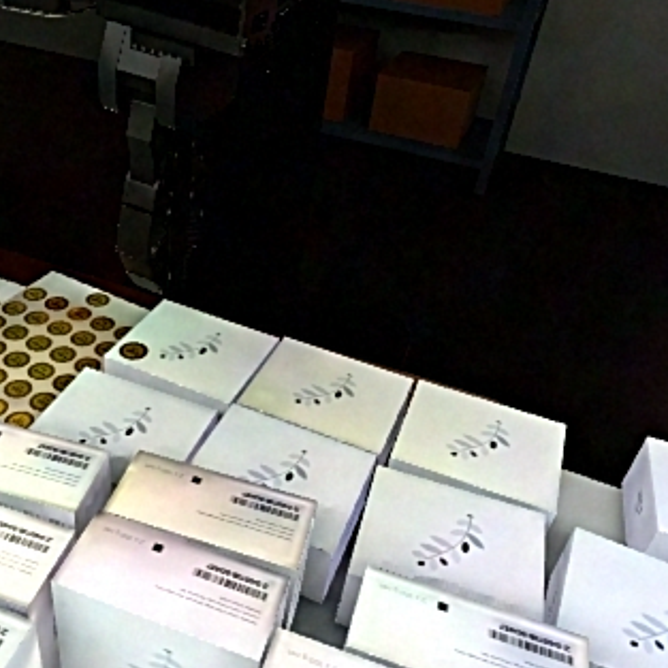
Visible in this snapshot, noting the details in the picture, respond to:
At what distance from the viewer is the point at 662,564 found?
463mm

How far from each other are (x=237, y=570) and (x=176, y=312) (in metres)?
0.276

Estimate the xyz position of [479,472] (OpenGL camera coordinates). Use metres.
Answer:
(0.088, -0.088, -0.499)

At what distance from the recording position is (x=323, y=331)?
4.811ft

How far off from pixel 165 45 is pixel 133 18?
26 mm

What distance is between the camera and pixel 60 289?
2.180ft

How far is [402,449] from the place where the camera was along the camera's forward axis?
50.5cm

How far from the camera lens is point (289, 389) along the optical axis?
536 mm

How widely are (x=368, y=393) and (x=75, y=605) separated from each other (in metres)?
0.264

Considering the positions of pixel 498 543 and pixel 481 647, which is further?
pixel 498 543

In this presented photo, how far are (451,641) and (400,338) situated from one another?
1147 millimetres

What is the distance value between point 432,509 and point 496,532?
3.8 cm

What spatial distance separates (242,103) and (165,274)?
612 millimetres

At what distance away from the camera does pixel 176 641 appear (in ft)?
1.094

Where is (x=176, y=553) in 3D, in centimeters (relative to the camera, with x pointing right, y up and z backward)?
(-7.7, -10.6, -36.0)

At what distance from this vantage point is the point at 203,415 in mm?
499

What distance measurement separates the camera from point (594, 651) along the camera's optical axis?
16.02 inches

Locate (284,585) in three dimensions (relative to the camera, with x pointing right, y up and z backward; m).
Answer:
(-0.025, -0.118, -0.357)

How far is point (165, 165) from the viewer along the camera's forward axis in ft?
1.579
